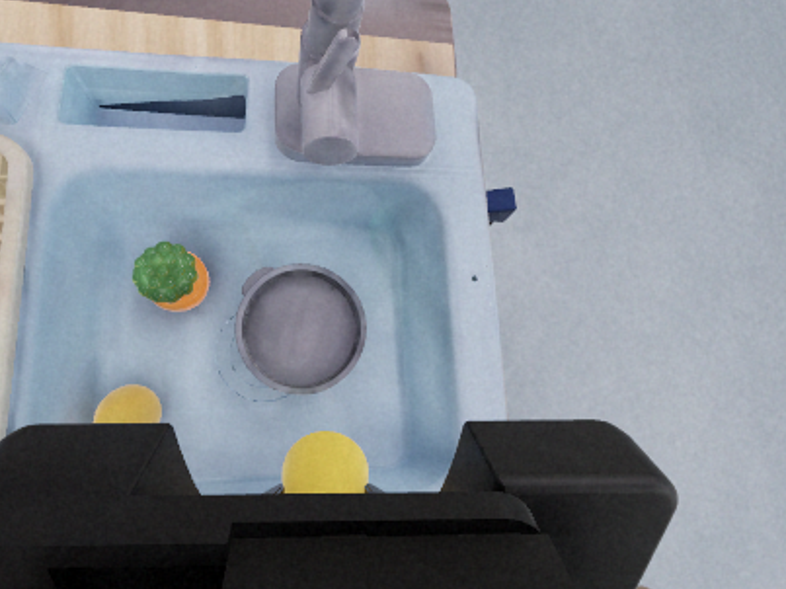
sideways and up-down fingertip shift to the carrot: left by 82 mm and up by 49 mm
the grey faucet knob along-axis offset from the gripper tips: 81 mm
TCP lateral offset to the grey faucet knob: right by 7 mm
